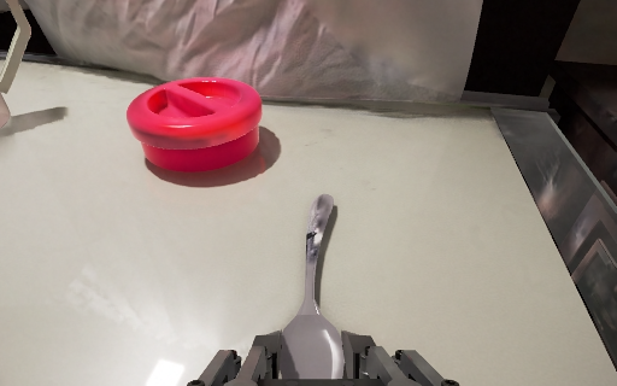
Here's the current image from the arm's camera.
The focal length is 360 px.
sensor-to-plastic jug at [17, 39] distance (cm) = 41.3
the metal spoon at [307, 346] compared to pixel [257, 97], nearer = metal spoon at [307, 346]
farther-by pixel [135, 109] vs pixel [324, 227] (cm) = 6.1
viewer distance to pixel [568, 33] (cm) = 53.0
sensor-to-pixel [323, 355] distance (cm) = 21.2
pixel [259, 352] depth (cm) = 14.1
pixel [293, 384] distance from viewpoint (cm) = 12.8
